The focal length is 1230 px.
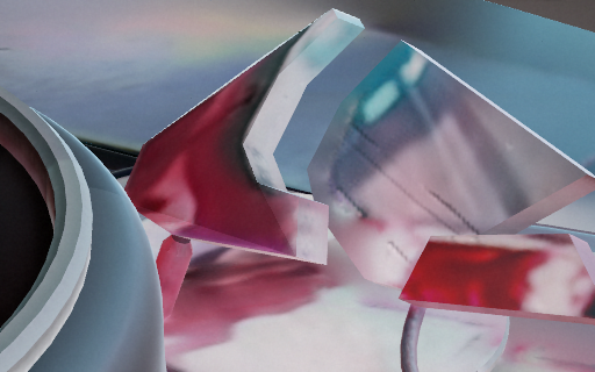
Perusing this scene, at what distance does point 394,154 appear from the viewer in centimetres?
31.3

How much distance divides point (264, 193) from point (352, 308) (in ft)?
0.150

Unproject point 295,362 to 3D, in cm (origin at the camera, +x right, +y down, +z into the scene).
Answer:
(0.0, 4.2, 29.1)

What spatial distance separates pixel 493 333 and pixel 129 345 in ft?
0.707

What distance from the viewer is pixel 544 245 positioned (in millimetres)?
291

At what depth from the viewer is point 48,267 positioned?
0.356 ft

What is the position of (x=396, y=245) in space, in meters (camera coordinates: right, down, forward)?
(0.024, 0.015, 0.300)

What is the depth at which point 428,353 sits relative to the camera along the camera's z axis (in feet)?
0.986

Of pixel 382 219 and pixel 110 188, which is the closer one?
pixel 110 188

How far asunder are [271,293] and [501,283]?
0.064 m

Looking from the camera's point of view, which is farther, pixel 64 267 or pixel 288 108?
pixel 288 108

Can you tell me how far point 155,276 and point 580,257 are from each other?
0.604 ft

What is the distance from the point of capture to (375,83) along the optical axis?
0.324 meters

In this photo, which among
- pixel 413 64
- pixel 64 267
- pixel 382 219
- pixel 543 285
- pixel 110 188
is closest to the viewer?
pixel 64 267

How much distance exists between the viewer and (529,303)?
0.922ft

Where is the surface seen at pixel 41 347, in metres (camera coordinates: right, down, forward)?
(-0.021, 0.013, 0.101)

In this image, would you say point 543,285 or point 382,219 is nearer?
point 543,285

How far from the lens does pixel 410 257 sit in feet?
0.978

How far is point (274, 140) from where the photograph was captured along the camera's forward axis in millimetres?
301

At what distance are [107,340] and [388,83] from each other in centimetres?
22.4

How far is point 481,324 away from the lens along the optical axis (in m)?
0.316

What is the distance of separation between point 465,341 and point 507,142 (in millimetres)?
51

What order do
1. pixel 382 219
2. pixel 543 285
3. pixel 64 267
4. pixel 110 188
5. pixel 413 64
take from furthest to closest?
pixel 413 64
pixel 382 219
pixel 543 285
pixel 110 188
pixel 64 267
